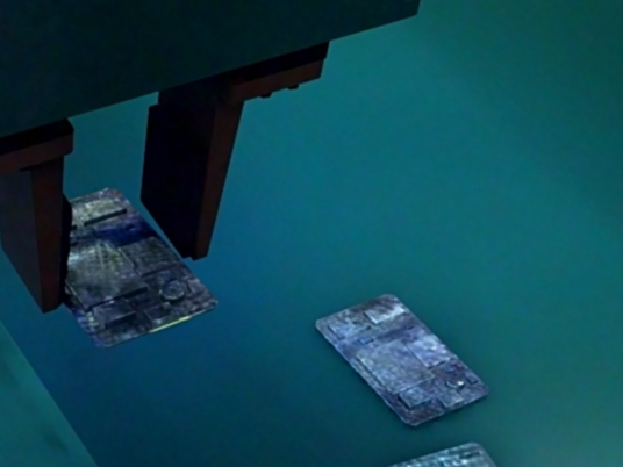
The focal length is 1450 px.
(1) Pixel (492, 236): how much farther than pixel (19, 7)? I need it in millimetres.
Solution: About 291 millimeters.
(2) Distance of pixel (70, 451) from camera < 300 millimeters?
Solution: no
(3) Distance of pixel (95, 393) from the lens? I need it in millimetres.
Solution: I'd estimate 492 millimeters.
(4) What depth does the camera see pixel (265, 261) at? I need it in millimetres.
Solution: Maybe 553 millimeters.
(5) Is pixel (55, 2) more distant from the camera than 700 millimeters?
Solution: no
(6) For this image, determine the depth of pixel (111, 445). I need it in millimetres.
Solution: 473 millimeters, roughly.
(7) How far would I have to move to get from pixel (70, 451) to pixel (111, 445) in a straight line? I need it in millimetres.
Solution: Somewhere around 13 millimeters.
